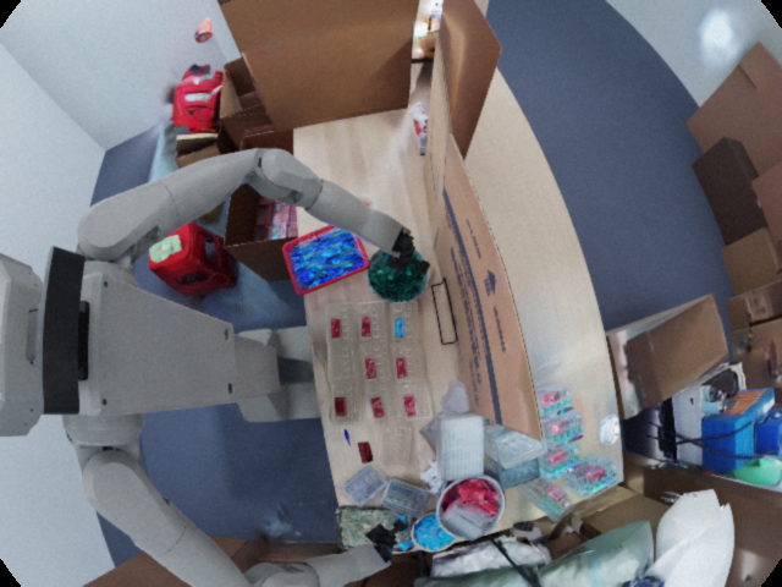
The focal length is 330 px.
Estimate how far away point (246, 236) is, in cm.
172.8
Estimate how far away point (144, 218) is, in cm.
45.1
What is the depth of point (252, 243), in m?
1.463
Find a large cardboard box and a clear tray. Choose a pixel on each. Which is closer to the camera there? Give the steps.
Large cardboard box: at (457, 256), depth ~ 89.9 cm
Clear tray: at (374, 314), depth ~ 124.8 cm
Compare the depths: 89.9 < 124.8
Closer: large cardboard box
